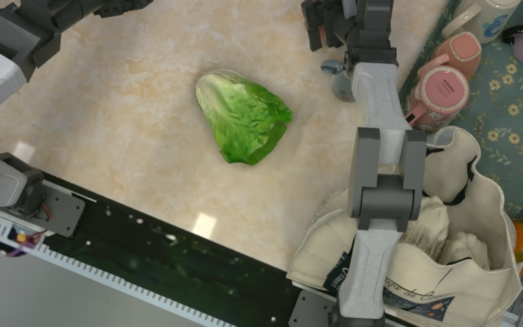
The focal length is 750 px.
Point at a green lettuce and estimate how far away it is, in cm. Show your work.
Location: (250, 118)
Endpoints: (194, 91), (276, 145)
Size in pixels = sqrt((276 - 194)^2 + (145 - 91)^2) = 98 px
True size ≈ 17.8 cm
Depth = focal length * true size / size in pixels = 750 * 17.8 / 98 = 136.2 cm
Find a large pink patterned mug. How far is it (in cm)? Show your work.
Location: (426, 111)
Endpoints: (416, 84), (456, 114)
Size in pixels = sqrt((456 - 416)^2 + (114 - 84)^2) = 50 px
True size ≈ 8.6 cm
Depth = focal length * true size / size in pixels = 750 * 8.6 / 50 = 129.0 cm
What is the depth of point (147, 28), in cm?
140.9
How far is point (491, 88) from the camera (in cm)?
139.1
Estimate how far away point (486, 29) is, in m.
1.355
